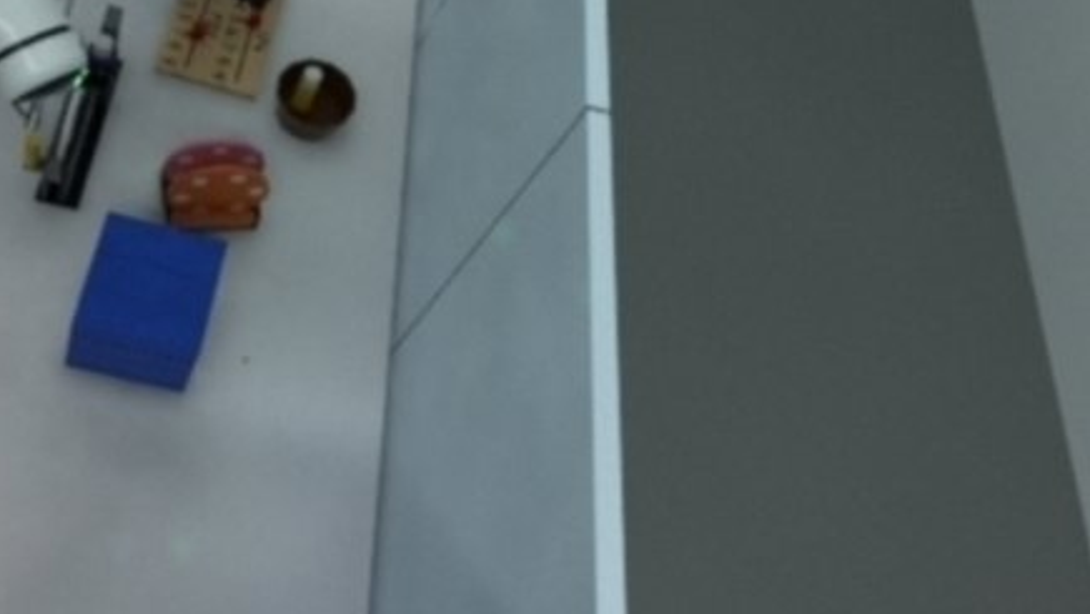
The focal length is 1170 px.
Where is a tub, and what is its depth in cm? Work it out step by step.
Location: (329, 106)
Edge pixels: (285, 130), (338, 69)
Apparent size = √((338 - 285)² + (130 - 69)²) = 81 px
Real size ≈ 9.7 cm
Depth = focal length · real size / apparent size = 1170 · 9.7 / 81 = 140.1 cm
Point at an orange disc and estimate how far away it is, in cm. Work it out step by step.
Location: (194, 189)
Edge pixels: (168, 189), (269, 189)
Apparent size = 269 - 168 = 101 px
Real size ≈ 10.3 cm
Depth = focal length · real size / apparent size = 1170 · 10.3 / 101 = 119.3 cm
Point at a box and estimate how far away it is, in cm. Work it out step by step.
Location: (141, 289)
Edge pixels: (125, 380), (164, 225)
Apparent size = √((164 - 125)² + (380 - 225)²) = 160 px
Real size ≈ 15.7 cm
Depth = focal length · real size / apparent size = 1170 · 15.7 / 160 = 114.8 cm
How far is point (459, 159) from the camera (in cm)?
115.3
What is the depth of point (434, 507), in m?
0.988
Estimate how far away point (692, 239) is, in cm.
241.7
